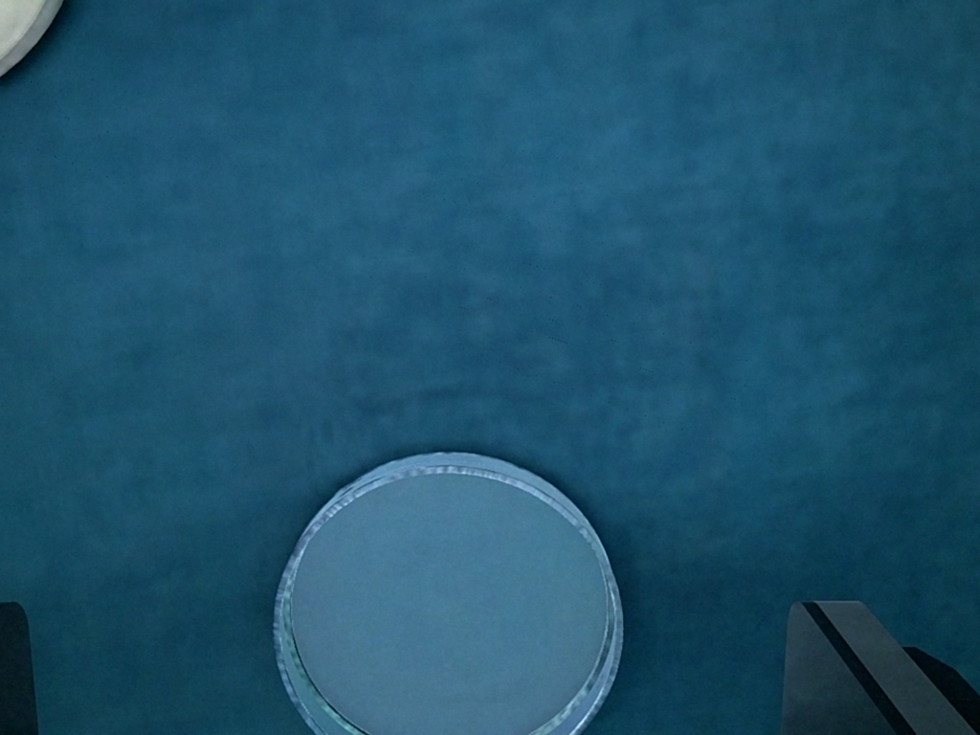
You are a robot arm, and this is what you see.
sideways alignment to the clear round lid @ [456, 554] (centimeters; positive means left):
-0.3
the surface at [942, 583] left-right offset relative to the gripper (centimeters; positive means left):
-9.2
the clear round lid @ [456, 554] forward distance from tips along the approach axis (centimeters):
5.9
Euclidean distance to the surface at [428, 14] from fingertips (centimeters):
10.0
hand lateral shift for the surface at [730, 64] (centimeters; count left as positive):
-4.8
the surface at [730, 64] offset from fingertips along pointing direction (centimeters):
6.0
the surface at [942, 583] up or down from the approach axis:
down
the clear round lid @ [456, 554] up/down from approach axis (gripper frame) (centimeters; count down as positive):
1.1
